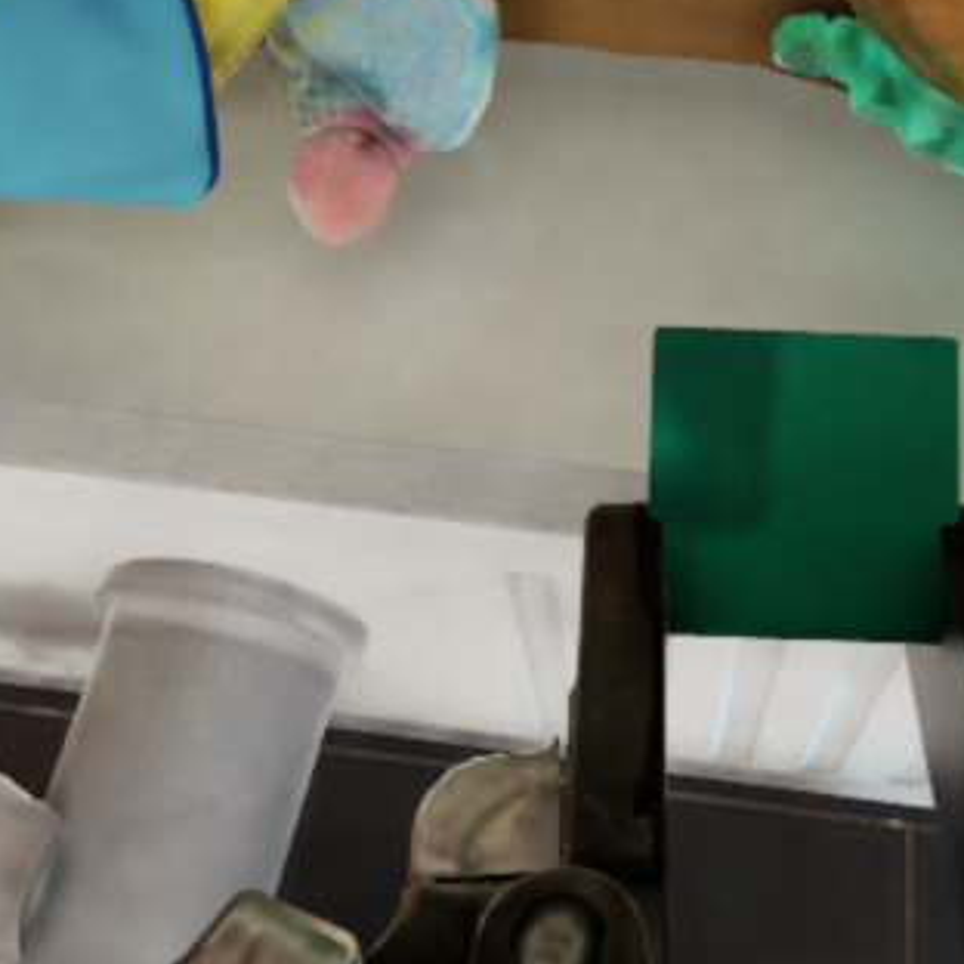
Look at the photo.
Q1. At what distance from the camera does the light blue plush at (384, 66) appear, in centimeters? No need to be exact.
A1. About 18 centimeters

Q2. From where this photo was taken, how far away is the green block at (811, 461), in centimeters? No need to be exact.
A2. About 11 centimeters

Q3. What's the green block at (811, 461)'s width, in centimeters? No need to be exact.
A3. About 3 centimeters

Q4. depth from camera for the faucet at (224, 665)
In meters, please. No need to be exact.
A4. About 0.19 meters

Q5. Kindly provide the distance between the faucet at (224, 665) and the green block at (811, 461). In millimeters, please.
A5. About 119 millimeters

